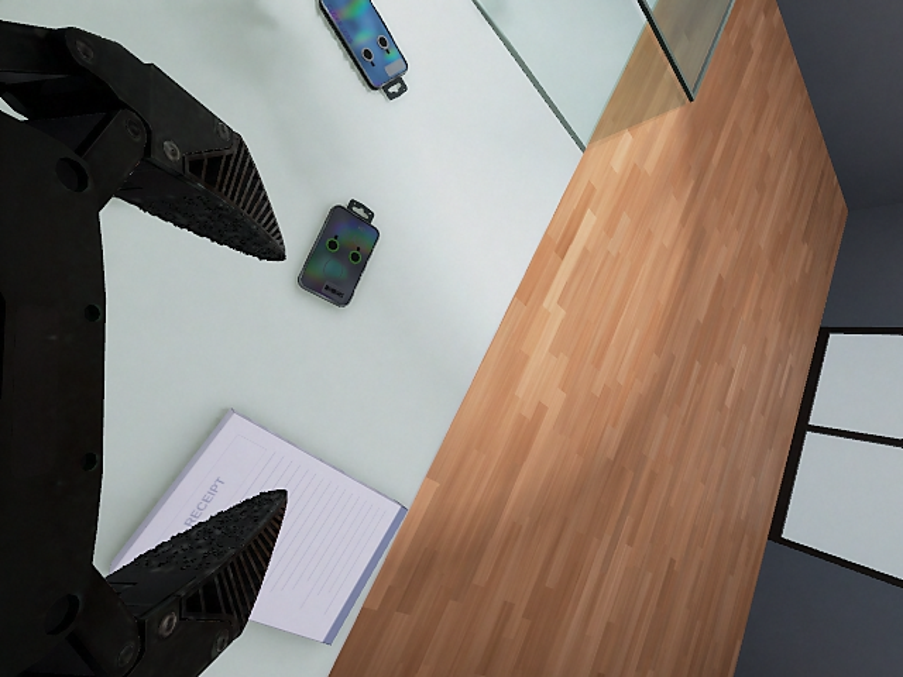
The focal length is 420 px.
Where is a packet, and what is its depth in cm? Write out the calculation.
Pixel: (346, 258)
Edges: (316, 238), (368, 263)
Span in the image = √((368 - 316)² + (263 - 238)²) = 58 px
Actual span ≈ 5.6 cm
Distance from the camera = focal length × actual span / span in the image = 420 × 5.6 / 58 = 40.6 cm
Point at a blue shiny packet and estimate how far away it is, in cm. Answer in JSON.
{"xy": [360, 21], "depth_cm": 42.2}
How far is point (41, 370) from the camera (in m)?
0.06
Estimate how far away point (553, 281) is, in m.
1.73
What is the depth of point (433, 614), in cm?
144.6
